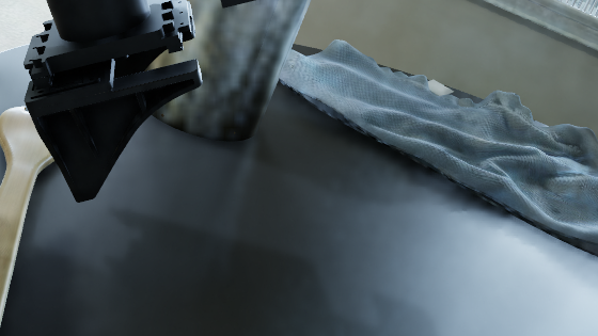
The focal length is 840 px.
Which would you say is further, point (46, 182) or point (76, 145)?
point (46, 182)

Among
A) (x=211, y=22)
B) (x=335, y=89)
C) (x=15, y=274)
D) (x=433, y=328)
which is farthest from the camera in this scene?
(x=335, y=89)

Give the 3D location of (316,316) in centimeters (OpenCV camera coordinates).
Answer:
(1.2, 10.2, 58.1)

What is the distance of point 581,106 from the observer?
144.3 centimetres

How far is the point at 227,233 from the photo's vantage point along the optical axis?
638mm

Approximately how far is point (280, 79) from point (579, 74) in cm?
69.4

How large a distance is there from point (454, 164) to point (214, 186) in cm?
29.8

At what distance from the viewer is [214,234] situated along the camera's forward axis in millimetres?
630

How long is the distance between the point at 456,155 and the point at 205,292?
0.44 metres

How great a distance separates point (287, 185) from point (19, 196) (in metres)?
0.25

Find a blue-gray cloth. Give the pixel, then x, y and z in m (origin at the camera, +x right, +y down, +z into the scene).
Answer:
(465, 138), at (0.191, -0.034, 0.964)

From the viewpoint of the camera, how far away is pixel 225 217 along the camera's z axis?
65.8cm

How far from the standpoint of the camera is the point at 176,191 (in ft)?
2.19

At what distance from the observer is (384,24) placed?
1520 millimetres

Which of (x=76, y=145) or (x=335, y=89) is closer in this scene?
(x=76, y=145)

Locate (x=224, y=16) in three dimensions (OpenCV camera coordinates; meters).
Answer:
(-0.062, -0.128, 0.714)

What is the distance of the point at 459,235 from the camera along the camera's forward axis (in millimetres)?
774

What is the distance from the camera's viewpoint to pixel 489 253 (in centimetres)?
76.2
